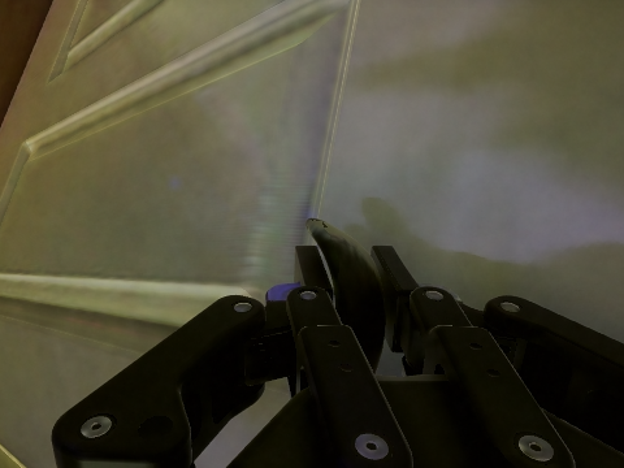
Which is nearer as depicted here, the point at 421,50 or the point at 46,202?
the point at 421,50

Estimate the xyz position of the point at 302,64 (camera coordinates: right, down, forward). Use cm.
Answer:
(-0.6, -10.6, 28.9)

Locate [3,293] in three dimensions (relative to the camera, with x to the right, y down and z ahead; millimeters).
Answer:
(-357, 68, 505)

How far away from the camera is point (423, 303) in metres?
0.125

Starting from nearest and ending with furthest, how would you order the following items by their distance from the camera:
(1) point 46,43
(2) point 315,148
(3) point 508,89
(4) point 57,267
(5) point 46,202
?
1. (3) point 508,89
2. (2) point 315,148
3. (4) point 57,267
4. (5) point 46,202
5. (1) point 46,43

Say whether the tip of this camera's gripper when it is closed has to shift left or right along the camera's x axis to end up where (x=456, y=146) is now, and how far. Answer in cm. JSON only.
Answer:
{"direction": "right", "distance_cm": 4.9}

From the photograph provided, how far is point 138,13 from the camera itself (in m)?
0.540

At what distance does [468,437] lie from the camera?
0.085 metres

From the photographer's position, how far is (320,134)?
0.266m

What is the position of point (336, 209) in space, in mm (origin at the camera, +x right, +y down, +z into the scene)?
(11, -12, 226)

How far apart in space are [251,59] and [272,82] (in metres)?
0.050

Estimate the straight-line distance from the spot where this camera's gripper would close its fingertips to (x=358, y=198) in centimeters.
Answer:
5.6

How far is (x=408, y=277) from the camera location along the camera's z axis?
0.479 ft

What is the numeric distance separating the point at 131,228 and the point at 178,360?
28.2 centimetres

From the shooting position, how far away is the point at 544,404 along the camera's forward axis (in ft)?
0.409

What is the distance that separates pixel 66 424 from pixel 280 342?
0.179ft

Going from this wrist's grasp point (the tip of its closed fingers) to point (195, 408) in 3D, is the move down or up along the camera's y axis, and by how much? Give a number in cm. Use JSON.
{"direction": "down", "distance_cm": 2.6}

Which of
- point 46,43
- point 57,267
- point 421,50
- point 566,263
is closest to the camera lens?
point 566,263

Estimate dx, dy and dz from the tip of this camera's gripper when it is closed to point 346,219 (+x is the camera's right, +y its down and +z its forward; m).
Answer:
(0.005, -0.021, 0.047)

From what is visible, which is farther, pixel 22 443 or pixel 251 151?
pixel 22 443

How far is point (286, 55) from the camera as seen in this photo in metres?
0.297

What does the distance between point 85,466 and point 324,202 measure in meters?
0.175

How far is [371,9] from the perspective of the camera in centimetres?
26.0

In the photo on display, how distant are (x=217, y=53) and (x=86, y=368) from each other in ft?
0.868

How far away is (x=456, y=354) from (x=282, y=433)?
3.9cm

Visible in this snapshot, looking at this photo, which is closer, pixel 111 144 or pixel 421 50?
pixel 421 50

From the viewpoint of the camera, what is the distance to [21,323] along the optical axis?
42.2 cm
